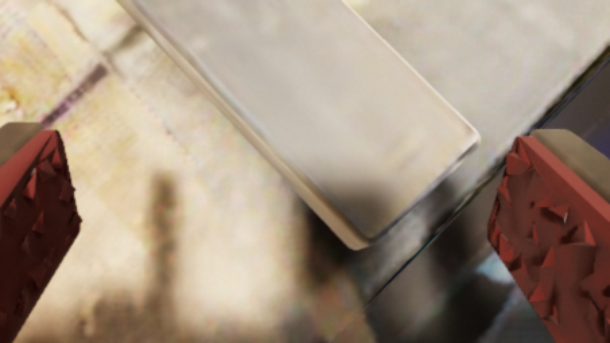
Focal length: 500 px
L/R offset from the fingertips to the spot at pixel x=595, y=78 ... Right 84 mm.
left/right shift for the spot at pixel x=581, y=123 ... Right 79 mm.
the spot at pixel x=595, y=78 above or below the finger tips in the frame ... Above.
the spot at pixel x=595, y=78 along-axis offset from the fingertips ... 70 mm.
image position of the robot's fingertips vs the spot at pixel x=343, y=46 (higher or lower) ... Lower.
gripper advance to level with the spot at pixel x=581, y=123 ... 63 mm.
